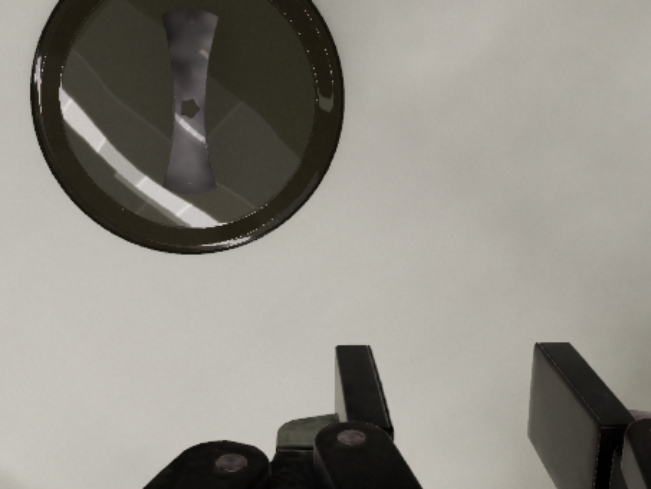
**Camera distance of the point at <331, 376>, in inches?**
Approx. 13.2in

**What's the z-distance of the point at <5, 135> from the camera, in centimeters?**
Approx. 29.7cm

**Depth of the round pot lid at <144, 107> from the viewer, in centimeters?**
Approx. 29.1cm

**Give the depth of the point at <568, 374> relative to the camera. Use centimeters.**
Approx. 15.3cm

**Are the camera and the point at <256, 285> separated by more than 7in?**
Yes

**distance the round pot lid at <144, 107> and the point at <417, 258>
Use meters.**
Approx. 0.119m

